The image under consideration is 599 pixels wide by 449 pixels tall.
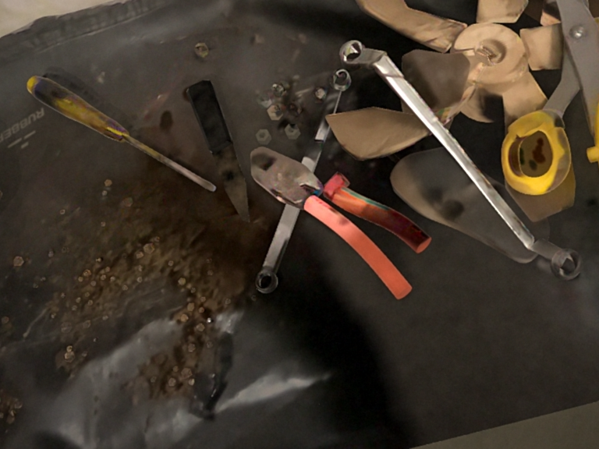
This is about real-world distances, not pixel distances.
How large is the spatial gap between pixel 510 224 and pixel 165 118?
0.331 meters

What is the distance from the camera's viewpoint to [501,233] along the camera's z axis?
1.455ft

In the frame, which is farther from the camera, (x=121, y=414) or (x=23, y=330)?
(x=23, y=330)

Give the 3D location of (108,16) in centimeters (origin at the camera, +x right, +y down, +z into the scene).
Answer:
(-19.0, -20.7, 61.7)

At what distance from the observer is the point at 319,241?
19.62 inches

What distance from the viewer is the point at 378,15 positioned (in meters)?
0.472

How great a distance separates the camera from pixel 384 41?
544mm

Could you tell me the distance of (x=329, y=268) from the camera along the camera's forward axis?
48.8cm

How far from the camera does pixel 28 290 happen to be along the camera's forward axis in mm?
557

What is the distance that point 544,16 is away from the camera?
0.504m

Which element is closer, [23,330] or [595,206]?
[595,206]

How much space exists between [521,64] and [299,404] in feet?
0.994

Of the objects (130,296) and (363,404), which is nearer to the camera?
(363,404)

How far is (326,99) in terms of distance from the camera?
1.753 ft

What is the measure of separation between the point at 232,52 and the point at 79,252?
0.768ft

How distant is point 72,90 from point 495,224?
436mm

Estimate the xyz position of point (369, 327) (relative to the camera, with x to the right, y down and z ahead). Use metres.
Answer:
(0.053, 0.079, 0.463)
